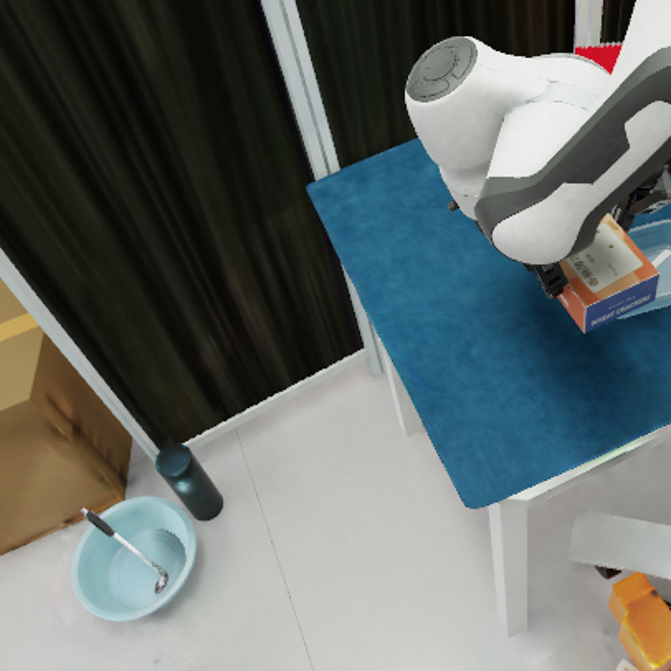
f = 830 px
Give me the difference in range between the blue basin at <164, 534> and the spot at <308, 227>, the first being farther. 0.30 m
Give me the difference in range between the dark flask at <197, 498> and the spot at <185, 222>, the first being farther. 0.35 m
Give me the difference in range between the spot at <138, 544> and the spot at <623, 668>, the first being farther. 0.36 m
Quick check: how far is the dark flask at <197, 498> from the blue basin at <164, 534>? 0.15 m
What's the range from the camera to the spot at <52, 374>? 1.59 m
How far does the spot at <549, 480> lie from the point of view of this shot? 0.92 m
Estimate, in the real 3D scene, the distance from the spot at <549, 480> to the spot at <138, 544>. 1.11 m
